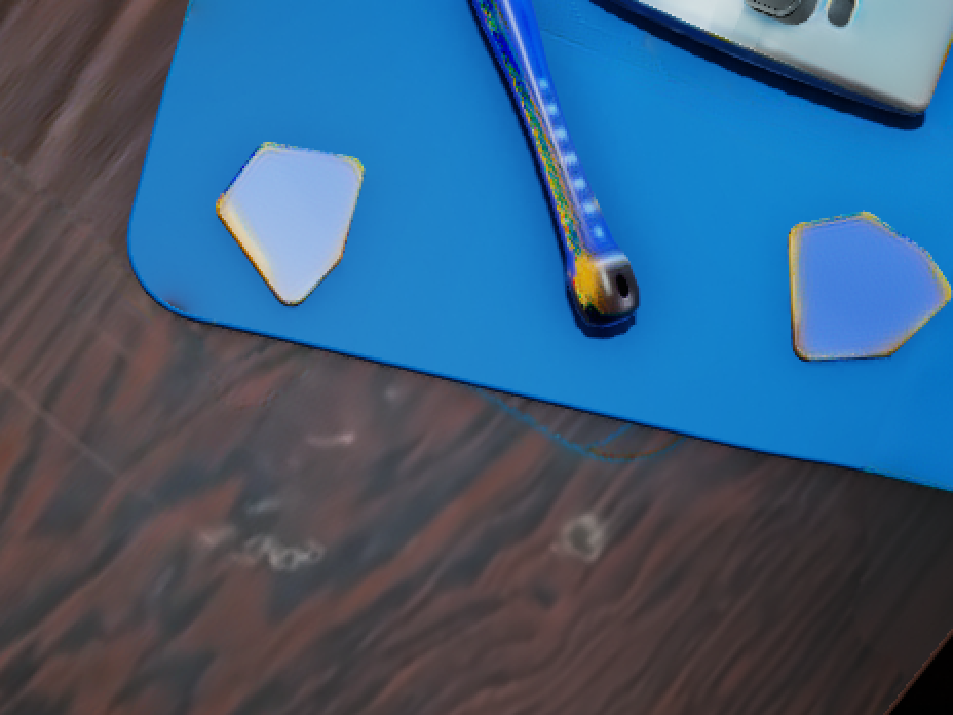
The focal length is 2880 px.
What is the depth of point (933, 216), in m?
0.547
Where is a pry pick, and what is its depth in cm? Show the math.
Position in the image: (302, 241)
Edges: (252, 265), (336, 154)
Apparent size = √((336 - 252)² + (265 - 154)²) = 139 px
Physical size ≈ 2.6 cm
Distance from the camera = focal length · physical size / apparent size = 2880 · 2.6 / 139 = 53.9 cm
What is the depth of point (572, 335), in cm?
53.2
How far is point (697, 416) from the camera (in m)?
0.531
